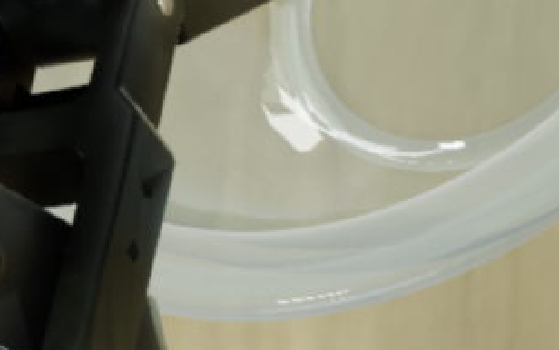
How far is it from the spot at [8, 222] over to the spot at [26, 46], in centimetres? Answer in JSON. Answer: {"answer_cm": 4}
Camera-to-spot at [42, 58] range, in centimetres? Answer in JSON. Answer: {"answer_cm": 26}
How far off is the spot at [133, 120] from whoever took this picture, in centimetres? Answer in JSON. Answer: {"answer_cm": 24}
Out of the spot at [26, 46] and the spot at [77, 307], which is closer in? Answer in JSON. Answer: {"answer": "spot at [77, 307]"}
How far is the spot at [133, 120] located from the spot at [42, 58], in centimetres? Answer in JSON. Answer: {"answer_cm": 3}
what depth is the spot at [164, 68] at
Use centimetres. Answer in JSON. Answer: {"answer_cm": 25}
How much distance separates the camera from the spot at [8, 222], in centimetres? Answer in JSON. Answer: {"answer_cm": 22}
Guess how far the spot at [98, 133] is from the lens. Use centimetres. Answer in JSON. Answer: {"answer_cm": 24}
